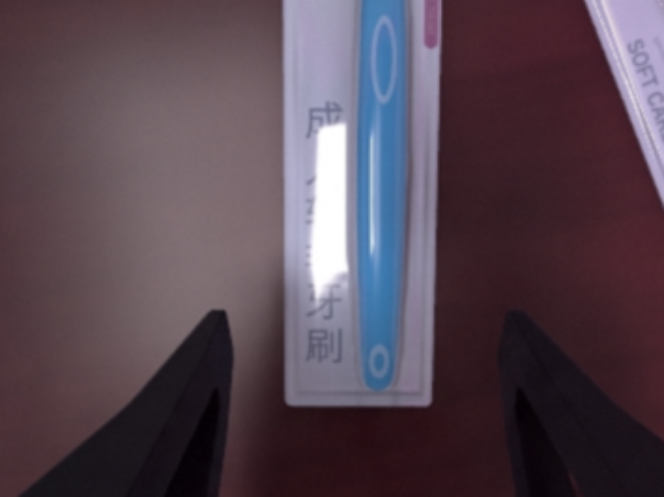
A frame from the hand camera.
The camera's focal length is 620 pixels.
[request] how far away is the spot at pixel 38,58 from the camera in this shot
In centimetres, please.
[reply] 16.3 cm
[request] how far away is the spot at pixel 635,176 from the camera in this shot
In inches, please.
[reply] 6.4 in
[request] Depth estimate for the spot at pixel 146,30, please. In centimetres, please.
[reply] 16.2 cm
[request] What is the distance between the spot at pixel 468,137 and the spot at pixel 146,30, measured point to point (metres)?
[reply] 0.088 m
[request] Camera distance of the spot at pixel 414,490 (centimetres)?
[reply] 17.4 cm
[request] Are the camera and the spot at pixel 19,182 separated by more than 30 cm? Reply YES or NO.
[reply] NO
